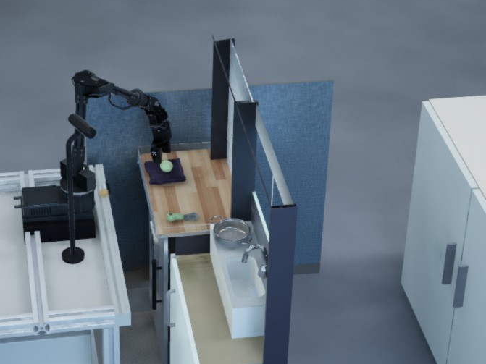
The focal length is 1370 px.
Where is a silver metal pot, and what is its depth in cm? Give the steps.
Pixel: (226, 234)
Endpoints: (213, 231), (250, 231)
Span in the image = 250 - 213 = 37 px
True span ≈ 9.6 cm
Depth = focal length * true span / span in the image = 1370 * 9.6 / 37 = 355.5 cm
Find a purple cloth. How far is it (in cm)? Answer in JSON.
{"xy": [177, 177], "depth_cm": 380.9}
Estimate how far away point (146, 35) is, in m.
5.614
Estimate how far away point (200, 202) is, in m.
3.732
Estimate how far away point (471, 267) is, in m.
3.540
